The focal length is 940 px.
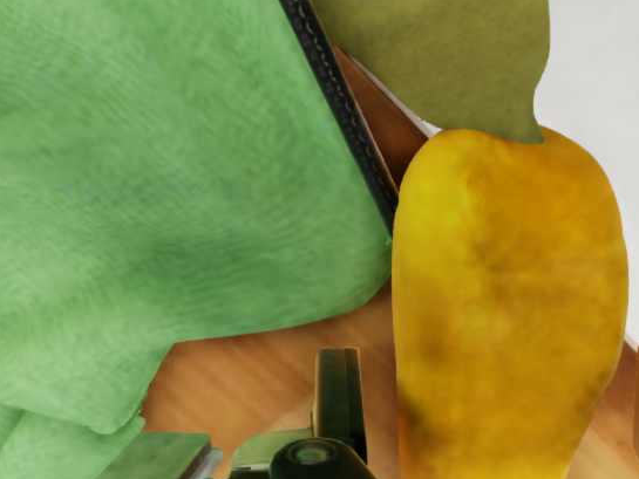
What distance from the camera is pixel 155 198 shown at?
0.509ft

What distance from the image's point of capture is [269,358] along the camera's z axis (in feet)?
0.571

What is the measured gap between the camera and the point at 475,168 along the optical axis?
135 mm

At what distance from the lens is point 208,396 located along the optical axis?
17.7cm

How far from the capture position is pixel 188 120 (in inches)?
5.93

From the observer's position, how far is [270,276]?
0.538 feet

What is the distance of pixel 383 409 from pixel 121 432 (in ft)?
0.162

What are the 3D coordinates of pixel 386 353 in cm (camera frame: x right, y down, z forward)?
(1.2, 2.1, 17.4)

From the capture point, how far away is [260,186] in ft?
0.511

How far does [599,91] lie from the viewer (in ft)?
2.443

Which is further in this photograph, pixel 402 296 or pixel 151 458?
pixel 402 296

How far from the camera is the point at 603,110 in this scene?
0.750 metres

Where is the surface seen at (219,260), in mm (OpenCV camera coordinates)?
(-18, 4, 165)

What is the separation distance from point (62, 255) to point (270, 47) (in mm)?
53

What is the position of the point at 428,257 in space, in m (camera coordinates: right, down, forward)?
(0.016, 0.003, 0.138)

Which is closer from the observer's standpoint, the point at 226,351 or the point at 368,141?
the point at 368,141

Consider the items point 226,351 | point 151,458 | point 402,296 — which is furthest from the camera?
point 226,351

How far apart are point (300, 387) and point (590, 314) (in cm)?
6.2

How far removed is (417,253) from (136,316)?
5.3cm

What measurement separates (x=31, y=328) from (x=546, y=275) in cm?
9.1

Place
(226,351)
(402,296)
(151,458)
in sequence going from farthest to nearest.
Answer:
(226,351)
(402,296)
(151,458)

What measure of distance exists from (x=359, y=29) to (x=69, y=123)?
4.9 cm
